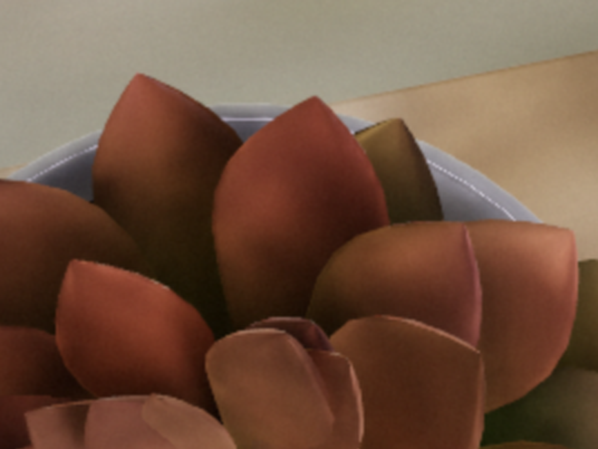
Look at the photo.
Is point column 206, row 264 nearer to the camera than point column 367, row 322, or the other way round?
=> Point column 367, row 322.
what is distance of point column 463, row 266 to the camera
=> About 7.3 cm.
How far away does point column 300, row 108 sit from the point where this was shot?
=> About 7.9 cm.
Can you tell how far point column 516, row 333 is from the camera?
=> About 8.1 cm.
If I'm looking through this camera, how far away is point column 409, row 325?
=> About 6.8 cm.
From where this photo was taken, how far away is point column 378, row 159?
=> About 8.1 cm.
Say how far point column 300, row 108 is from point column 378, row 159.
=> About 0.6 cm.
